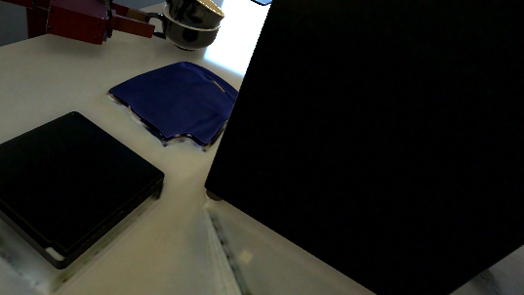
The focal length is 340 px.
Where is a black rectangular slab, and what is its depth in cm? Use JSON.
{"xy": [85, 187], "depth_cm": 32.1}
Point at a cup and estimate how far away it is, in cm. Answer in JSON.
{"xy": [195, 12], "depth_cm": 54.7}
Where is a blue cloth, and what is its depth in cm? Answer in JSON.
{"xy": [189, 105], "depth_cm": 47.9}
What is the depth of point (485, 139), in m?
0.226
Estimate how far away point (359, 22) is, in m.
0.227
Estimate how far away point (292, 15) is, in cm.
24.4
